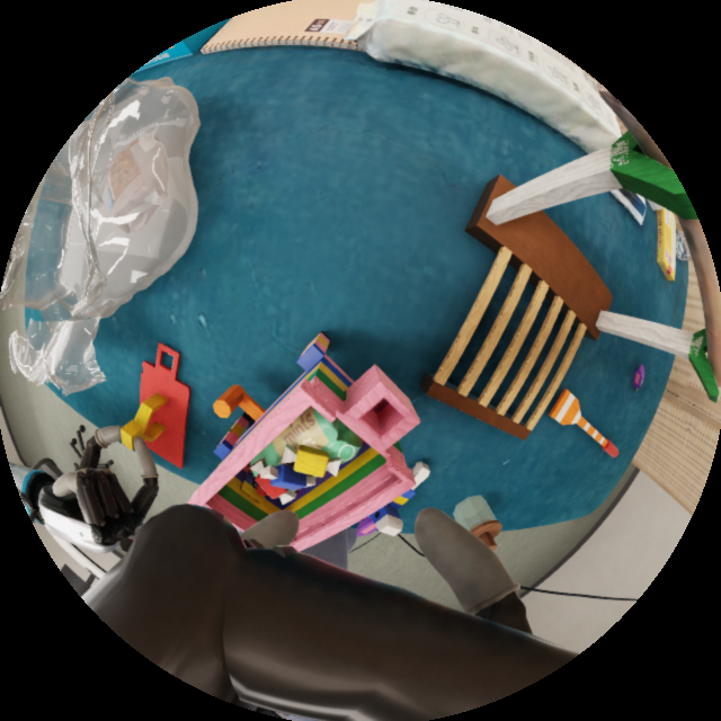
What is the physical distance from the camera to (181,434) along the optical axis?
0.228 metres

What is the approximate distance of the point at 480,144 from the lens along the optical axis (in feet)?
0.533

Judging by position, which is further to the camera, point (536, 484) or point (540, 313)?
point (536, 484)

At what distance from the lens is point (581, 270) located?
176 mm

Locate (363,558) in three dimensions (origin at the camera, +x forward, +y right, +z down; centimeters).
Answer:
(139.0, 2.0, 138.2)

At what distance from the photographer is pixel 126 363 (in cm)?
20.7

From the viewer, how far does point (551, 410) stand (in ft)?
0.779

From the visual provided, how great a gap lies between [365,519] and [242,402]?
20.8 cm

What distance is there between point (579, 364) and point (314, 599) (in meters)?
0.353

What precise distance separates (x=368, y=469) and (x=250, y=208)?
0.736 feet

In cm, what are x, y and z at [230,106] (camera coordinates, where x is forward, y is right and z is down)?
(13.7, -13.3, -25.9)

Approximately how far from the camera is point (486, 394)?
206 mm

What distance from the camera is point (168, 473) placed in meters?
1.141

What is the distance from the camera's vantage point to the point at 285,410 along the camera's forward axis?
0.105 meters

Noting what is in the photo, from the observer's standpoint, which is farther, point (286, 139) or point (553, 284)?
point (553, 284)

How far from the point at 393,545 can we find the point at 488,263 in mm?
1758

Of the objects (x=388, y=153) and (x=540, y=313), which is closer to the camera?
(x=388, y=153)

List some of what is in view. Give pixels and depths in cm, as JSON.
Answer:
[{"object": "plastic bag", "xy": [151, 211], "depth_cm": 11.7}, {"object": "brown slatted rack", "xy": [575, 291], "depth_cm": 18.2}, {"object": "blue sweet", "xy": [278, 475], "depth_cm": 14.0}, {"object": "orange white striped toy", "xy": [568, 409], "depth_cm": 23.4}, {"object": "yellow sweet", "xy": [319, 465], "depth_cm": 14.5}, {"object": "red slab", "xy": [161, 403], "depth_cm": 20.5}]
